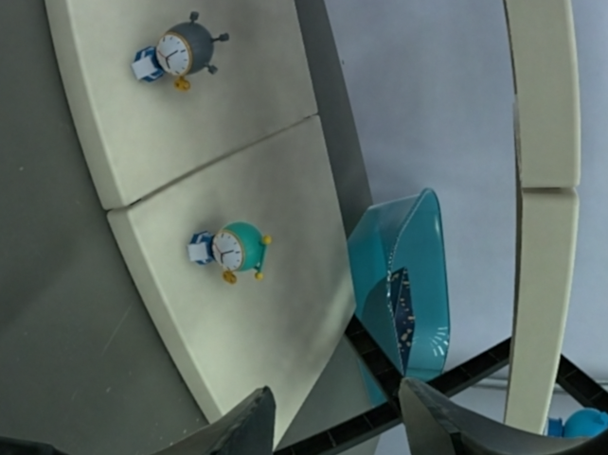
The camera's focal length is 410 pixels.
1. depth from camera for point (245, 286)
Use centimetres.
Close to 29.3 centimetres.
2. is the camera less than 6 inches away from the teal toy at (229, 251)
no
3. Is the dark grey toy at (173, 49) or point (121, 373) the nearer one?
The dark grey toy at (173, 49) is in front.
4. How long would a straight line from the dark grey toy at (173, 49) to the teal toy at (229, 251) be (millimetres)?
Approximately 111 millimetres.
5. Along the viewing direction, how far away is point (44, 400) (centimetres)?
Close to 17.3 centimetres.
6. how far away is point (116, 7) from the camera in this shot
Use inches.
Roughly 7.6 inches.
